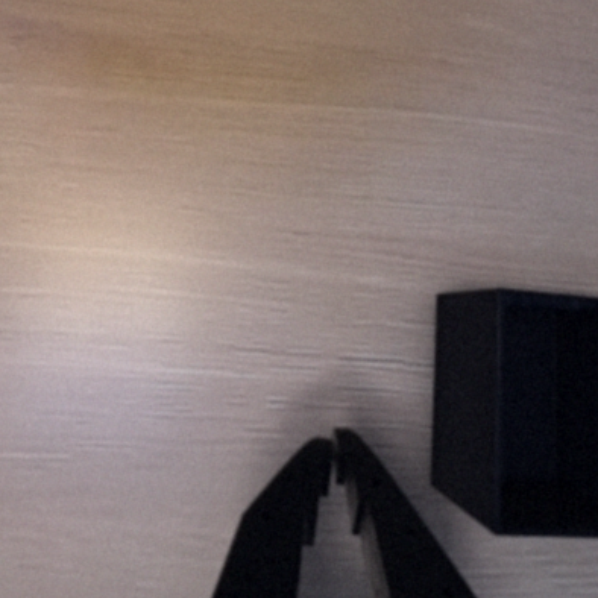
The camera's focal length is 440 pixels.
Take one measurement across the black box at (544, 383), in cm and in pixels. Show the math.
Real size ≈ 7.0 cm
Edges: (540, 537), (547, 291)
Size in the image = √((547 − 540)² + (537 − 291)²) = 246 px
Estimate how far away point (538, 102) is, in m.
0.182
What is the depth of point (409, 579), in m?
0.070
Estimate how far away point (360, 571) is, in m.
0.153
